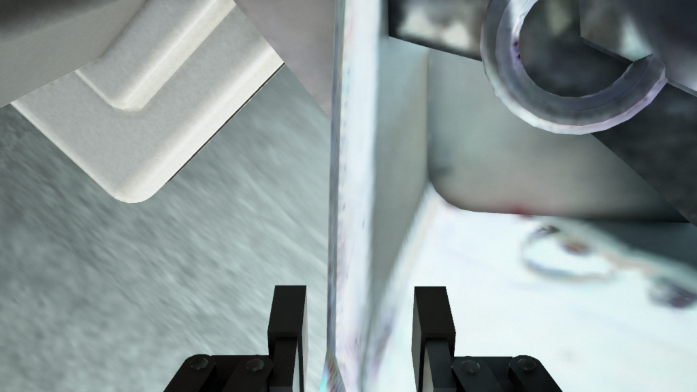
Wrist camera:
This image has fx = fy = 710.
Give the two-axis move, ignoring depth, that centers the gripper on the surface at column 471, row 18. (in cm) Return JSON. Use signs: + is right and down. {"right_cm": 2.1, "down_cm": -6.6}
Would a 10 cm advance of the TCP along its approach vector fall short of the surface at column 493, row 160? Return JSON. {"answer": false}
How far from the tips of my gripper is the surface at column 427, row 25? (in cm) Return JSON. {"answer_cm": 6.6}
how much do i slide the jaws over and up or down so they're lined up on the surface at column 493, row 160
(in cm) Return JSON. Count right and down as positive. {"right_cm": 4.4, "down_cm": -0.4}
